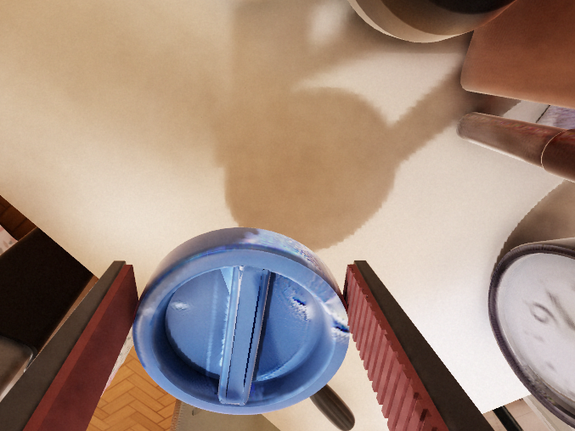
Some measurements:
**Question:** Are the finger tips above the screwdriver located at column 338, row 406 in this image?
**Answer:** Yes.

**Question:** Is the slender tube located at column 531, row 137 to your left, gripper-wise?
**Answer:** No

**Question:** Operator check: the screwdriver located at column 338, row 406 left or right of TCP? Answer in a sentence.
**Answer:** With respect to the fingers, the screwdriver located at column 338, row 406 is located on the right.

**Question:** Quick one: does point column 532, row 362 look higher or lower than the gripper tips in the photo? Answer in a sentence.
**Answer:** Point column 532, row 362 is lower in the photo.

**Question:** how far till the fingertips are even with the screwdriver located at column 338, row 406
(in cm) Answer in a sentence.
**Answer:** The fingertips would come level with the screwdriver located at column 338, row 406 after a forward move of 4.7 cm.

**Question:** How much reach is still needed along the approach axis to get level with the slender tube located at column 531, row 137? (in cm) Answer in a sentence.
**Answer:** The forward distance from the fingertips along the tool axis to the slender tube located at column 531, row 137 is 1.1 cm.

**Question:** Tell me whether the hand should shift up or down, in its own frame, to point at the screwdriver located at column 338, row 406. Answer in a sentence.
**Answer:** In gripper coordinates, pointing straight at the screwdriver located at column 338, row 406 requires the gripper to move down.

